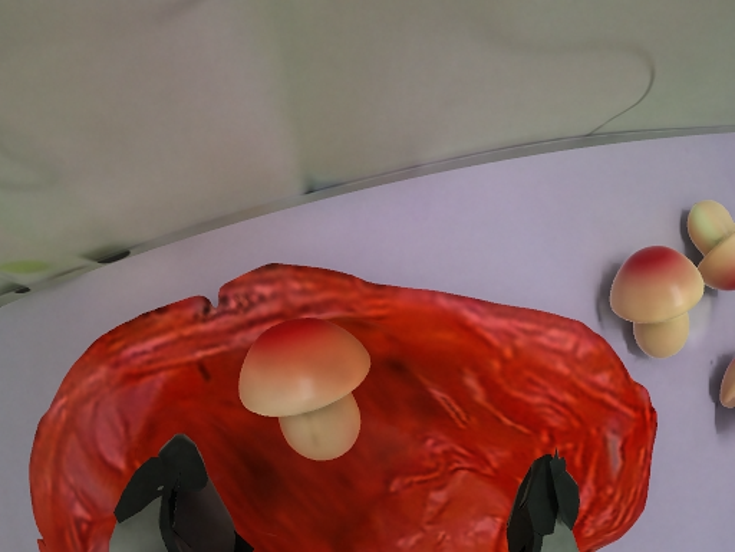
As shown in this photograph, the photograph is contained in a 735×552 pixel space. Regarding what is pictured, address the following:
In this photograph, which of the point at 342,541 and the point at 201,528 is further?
the point at 342,541

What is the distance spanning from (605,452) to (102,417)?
266 mm

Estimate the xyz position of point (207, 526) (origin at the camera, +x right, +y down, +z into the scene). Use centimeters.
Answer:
(-4.4, 6.9, 8.1)

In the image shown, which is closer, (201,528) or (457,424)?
(201,528)

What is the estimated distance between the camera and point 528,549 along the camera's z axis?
0.255 ft

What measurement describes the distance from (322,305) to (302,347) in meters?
0.026

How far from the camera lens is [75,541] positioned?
0.120 meters

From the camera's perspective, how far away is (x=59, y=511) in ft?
0.407

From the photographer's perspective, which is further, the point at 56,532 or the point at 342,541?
the point at 342,541

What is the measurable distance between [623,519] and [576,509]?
4.98 inches

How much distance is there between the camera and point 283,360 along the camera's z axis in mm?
155

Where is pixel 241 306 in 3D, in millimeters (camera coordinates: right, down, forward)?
(-60, 15, 173)

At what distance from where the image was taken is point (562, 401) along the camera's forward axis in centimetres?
15.4

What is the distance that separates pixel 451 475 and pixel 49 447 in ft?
0.768

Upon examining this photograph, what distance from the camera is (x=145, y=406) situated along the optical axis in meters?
0.175

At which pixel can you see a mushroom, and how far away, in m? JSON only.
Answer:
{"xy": [303, 361], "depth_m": 0.154}

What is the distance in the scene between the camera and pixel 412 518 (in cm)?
19.4

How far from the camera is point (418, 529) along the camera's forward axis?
0.193 m
